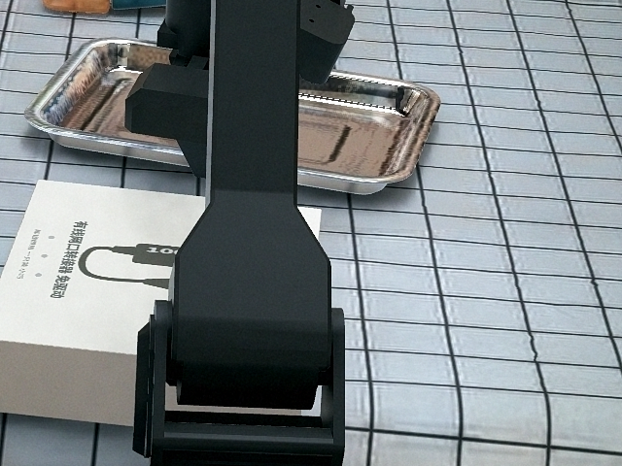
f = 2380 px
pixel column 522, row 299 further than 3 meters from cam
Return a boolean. False
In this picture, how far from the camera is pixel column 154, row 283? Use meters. The depth is 1.27 meters.
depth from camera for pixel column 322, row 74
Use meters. Close to 1.42 meters.
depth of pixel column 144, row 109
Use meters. It's about 1.38 meters away.
